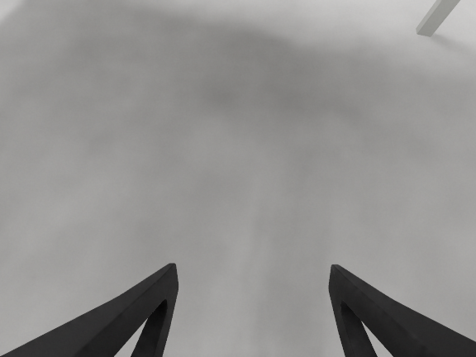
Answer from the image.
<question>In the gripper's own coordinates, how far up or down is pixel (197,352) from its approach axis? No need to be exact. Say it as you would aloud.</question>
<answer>Twenty-seven centimetres down.</answer>
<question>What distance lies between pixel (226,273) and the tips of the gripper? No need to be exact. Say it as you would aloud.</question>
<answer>Thirty centimetres.</answer>
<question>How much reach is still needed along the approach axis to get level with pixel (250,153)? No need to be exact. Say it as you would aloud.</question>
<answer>Forty centimetres.</answer>
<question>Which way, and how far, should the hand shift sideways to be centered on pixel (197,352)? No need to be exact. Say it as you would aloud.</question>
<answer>Seven centimetres to the left.</answer>
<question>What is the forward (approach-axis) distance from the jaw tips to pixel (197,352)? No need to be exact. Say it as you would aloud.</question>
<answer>Fifteen centimetres.</answer>
